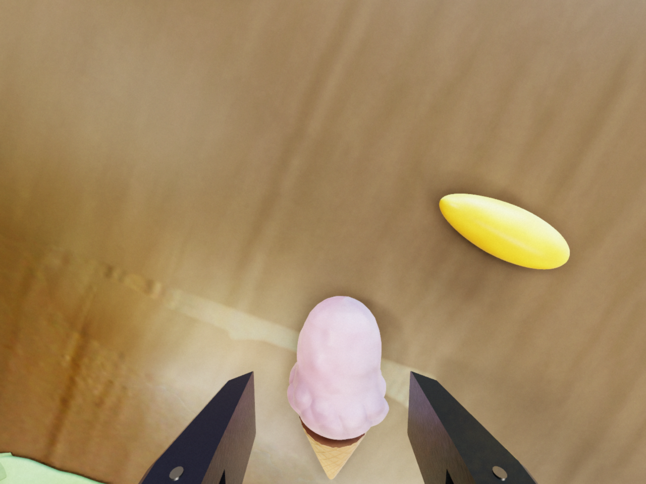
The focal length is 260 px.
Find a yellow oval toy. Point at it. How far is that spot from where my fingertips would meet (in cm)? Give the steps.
Where the fingertips would meet: pixel (331, 402), depth ~ 9.4 cm
Yellow oval toy: pixel (489, 228), depth ~ 10.4 cm
Forward = object depth - fingertip depth = 10.4 - 9.4 = 1.0 cm
Right of the fingertips ~ 6.3 cm
Down from the fingertips ~ -6.3 cm
Distance = sqrt(forward**2 + right**2 + down**2) = sqrt(1.0**2 + 6.3**2 + (-6.3)**2) = 9.0 cm
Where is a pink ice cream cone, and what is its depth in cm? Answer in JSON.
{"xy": [335, 375], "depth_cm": 9.5}
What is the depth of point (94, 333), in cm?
13.3
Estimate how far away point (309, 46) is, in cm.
11.6
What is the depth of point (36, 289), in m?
0.131
